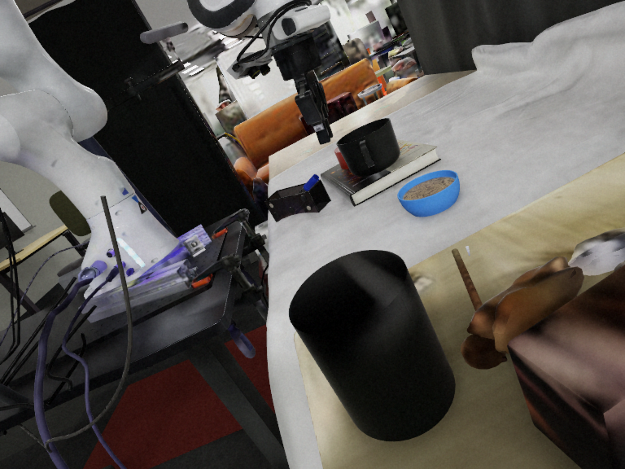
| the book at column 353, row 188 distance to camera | 31.5 inches |
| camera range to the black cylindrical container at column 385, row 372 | 8.0 inches |
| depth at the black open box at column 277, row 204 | 35.5 inches |
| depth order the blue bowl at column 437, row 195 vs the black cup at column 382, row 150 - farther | The black cup |
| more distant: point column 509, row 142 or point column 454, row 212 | Point column 509, row 142 |
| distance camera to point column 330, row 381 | 8.9 inches |
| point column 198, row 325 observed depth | 23.6 inches |
